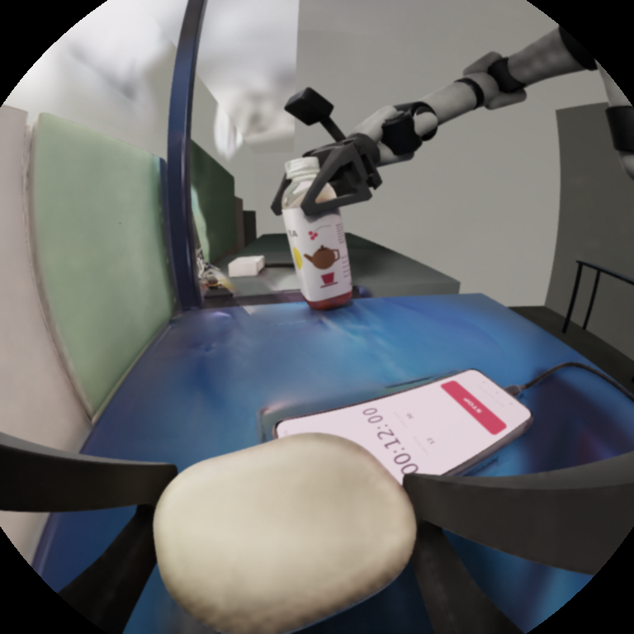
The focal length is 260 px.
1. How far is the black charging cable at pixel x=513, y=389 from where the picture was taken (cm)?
Approx. 15.3 centimeters.
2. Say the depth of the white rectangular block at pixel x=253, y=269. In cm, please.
Approx. 49.3 centimeters.
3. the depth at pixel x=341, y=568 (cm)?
Approx. 3.0 centimeters.
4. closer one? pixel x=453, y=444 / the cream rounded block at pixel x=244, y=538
The cream rounded block at pixel x=244, y=538.
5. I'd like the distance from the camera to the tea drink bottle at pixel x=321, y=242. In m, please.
Approx. 0.275 meters.
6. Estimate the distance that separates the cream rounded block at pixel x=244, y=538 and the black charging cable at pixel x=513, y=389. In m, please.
Approx. 0.199 meters.
